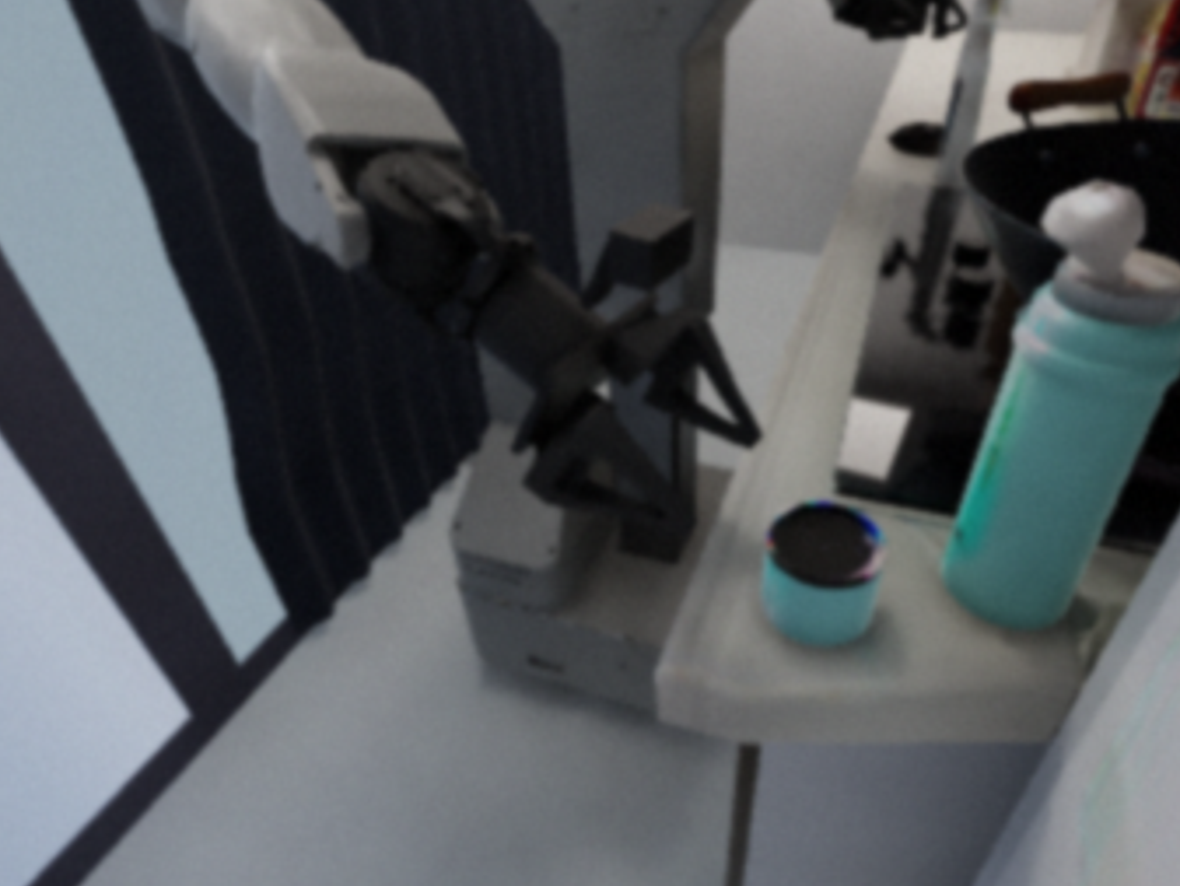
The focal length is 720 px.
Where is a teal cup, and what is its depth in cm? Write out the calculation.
Pixel: (821, 607)
Endpoints: (813, 643), (831, 504)
Apparent span = √((831 − 813)² + (643 − 504)²) = 140 px
True span ≈ 7.7 cm
Depth = focal length × true span / apparent span = 720 × 7.7 / 140 = 39.6 cm
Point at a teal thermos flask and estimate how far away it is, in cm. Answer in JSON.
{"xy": [1069, 397], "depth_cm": 31.3}
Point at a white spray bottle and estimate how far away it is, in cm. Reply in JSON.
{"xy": [971, 54], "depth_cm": 97.1}
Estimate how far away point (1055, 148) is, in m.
0.606
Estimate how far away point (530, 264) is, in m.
0.389
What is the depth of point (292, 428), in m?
1.350
